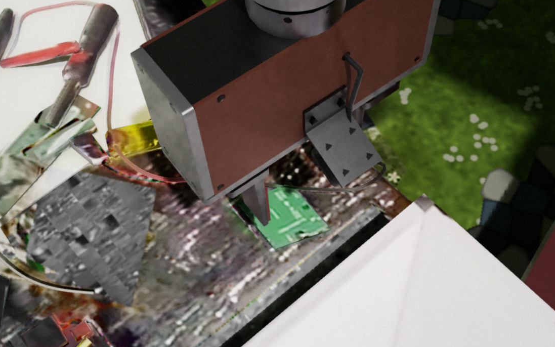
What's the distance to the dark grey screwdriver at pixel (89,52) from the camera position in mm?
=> 612 mm
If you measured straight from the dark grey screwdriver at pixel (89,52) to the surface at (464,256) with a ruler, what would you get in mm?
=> 338 mm
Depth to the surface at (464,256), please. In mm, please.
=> 485 mm
